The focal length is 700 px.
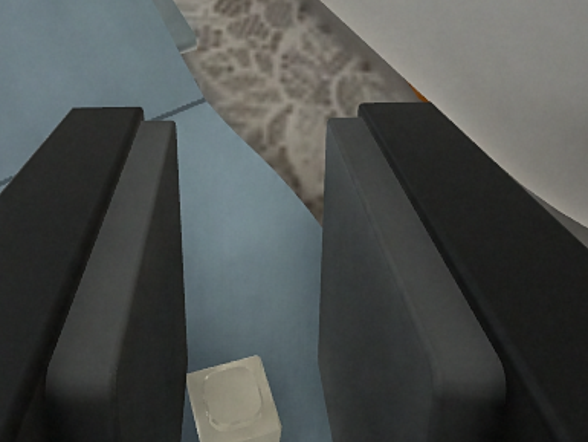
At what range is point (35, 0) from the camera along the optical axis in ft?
0.36

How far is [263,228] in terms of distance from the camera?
0.284ft

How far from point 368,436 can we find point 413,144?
0.02 m

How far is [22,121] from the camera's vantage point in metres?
0.10

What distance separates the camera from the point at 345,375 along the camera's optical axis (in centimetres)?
5.5

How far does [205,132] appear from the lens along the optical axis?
0.324 feet

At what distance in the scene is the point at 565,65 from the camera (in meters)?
0.07

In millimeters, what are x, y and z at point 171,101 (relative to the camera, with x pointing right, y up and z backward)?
(-19, 18, -105)

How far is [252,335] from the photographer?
0.263 ft

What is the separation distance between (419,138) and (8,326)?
0.113ft

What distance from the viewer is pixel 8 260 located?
0.04 m

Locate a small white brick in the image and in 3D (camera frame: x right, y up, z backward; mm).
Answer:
[235, 415], at (-6, -18, -67)

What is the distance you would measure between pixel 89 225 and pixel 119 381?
1.2 centimetres

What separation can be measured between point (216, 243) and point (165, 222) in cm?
3.4

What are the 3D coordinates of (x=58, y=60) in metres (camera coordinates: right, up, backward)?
(-0.037, 0.025, -0.105)
